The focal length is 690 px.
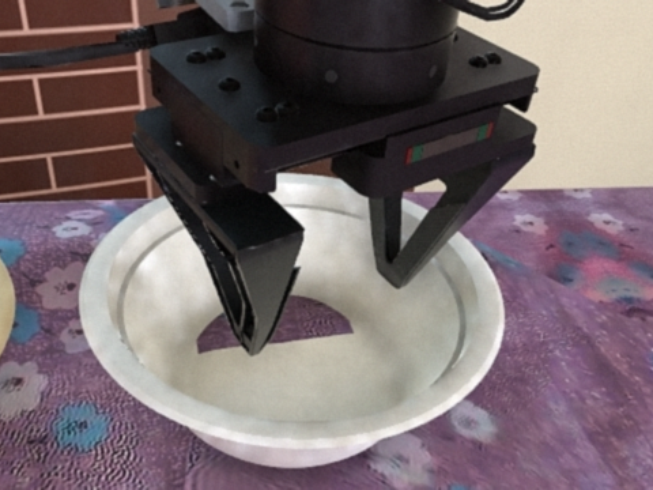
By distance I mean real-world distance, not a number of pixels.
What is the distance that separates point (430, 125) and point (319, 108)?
32 mm

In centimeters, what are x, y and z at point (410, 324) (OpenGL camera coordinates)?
(3.6, -3.4, -29.7)

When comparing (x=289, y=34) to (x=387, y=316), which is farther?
(x=387, y=316)

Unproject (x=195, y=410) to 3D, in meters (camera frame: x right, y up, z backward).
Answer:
(-0.039, -0.049, -0.202)

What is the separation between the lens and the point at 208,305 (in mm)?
311

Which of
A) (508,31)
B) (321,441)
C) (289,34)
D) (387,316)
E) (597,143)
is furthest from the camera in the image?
(597,143)

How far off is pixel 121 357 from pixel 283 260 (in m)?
0.07

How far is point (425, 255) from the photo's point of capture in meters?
0.26

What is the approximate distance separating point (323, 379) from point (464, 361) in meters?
0.08

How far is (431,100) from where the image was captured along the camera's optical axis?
0.19 metres

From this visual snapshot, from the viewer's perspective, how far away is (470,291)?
0.26m

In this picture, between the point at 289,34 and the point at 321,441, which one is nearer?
the point at 289,34

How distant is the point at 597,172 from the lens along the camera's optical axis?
1865 mm

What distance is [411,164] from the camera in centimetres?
19.2

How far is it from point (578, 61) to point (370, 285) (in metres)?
1.52

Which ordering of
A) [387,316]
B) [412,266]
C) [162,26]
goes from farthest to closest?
[387,316]
[412,266]
[162,26]

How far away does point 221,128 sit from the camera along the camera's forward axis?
0.17m

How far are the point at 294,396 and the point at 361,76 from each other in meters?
0.15

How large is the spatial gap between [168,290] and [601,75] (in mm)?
1635

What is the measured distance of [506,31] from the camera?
1.56 metres

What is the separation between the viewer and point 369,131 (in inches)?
6.96

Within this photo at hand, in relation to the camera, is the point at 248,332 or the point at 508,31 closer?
the point at 248,332

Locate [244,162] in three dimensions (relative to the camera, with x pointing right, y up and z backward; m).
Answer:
(-0.020, 0.020, -0.166)
